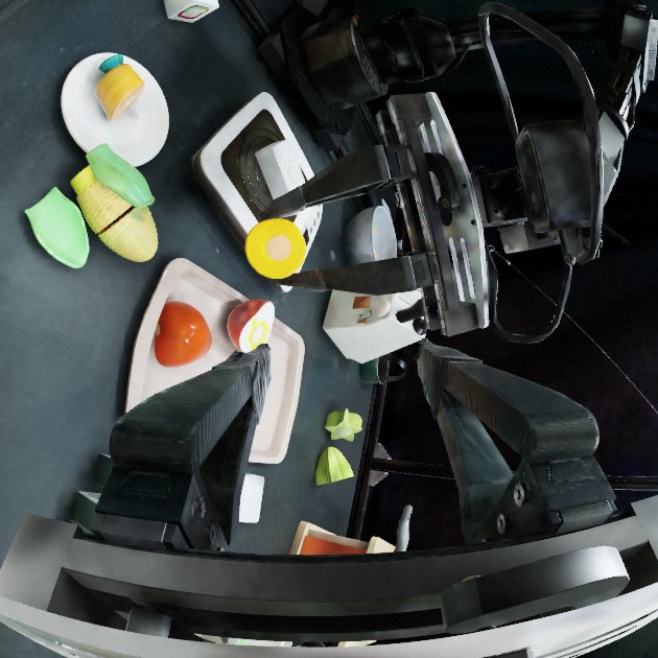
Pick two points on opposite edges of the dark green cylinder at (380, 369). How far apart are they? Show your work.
Physical size: about 7.7 cm
Edges: (359, 374), (405, 364)
Apparent size = sqrt((405 - 359)^2 + (374 - 364)^2) = 47 px
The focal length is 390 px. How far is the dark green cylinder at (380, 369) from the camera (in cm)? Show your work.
Distance from the camera = focal length * physical size / apparent size = 390 * 7.7 / 47 = 63.9 cm
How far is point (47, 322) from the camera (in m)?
0.201
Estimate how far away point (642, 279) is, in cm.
53.1
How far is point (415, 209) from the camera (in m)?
0.227
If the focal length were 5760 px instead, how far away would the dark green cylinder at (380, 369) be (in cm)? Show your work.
Distance from the camera = focal length * physical size / apparent size = 5760 * 7.7 / 47 = 943.7 cm
